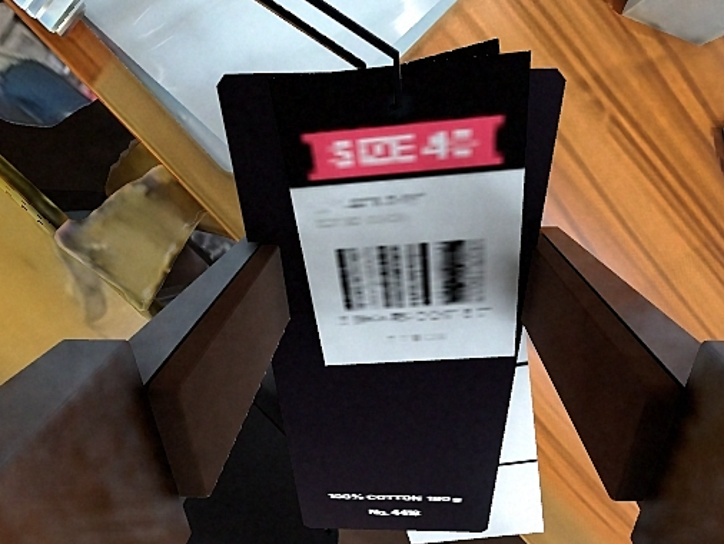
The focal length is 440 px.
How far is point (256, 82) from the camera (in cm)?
6.3
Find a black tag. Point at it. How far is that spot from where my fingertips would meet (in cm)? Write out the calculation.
Where the fingertips would meet: pixel (404, 269), depth ≈ 8.5 cm
Black tag: pixel (354, 185), depth ≈ 6.9 cm
Ahead = object depth − fingertip depth = 6.9 − 8.5 = -1.6 cm
Right of the fingertips ≈ -0.8 cm
Down from the fingertips ≈ -1.2 cm
Distance = √(ahead² + right² + down²) = √((-1.6)² + (-0.8)² + (-1.2)²) = 2.2 cm
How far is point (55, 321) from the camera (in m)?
0.23
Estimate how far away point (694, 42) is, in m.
0.19
